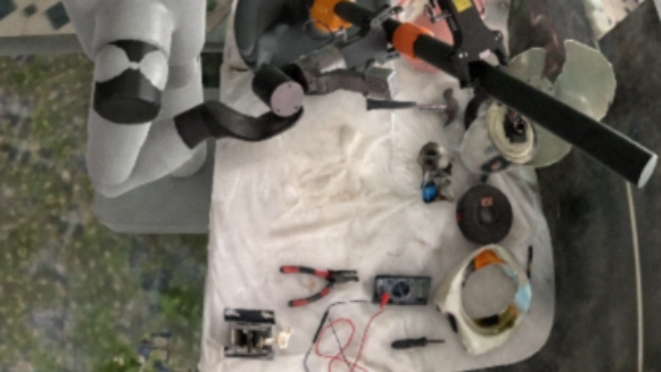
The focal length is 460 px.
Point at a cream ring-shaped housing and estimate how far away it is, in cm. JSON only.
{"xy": [498, 333], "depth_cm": 92.7}
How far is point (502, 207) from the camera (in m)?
1.065
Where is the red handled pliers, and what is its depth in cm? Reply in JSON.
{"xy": [331, 274], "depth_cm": 97.2}
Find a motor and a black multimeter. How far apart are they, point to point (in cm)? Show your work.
Motor: pixel (437, 188), depth ≈ 104.7 cm
Black multimeter: pixel (396, 286), depth ≈ 96.3 cm
Offset across the image ≈ 24.0 cm
Depth offset = 104.7 - 96.3 = 8.4 cm
Total distance = √(offset across the image² + depth offset²) = √(24.0² + 8.4²) = 25.4 cm
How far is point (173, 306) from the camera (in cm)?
153.8
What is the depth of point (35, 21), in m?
1.721
